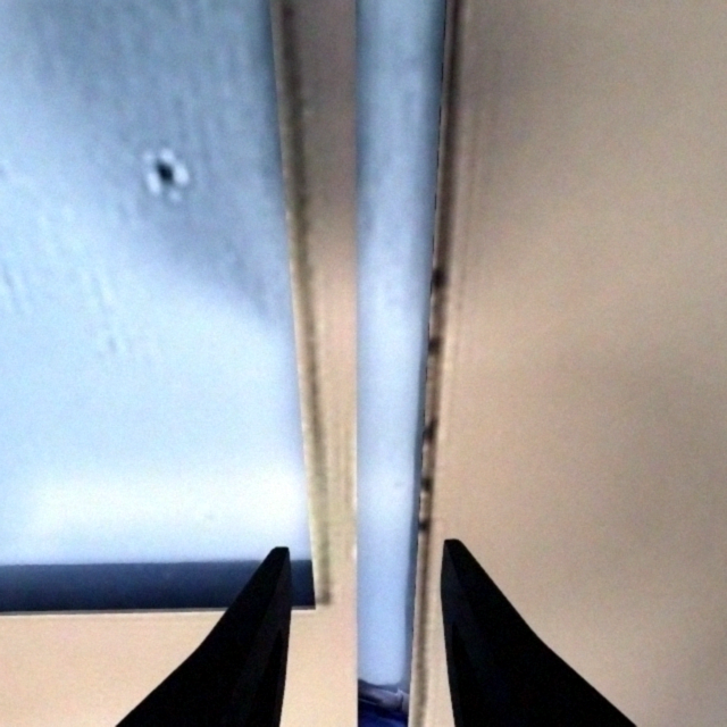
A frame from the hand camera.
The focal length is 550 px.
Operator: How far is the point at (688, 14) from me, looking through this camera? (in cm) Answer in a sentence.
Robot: It's roughly 11.0 centimetres from the lens.
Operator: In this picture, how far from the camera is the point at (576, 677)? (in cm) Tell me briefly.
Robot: 6.7 centimetres.
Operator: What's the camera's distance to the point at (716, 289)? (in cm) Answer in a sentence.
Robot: The depth is 13.4 centimetres.
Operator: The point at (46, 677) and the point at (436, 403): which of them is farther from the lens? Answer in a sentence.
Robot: My answer is the point at (46, 677).
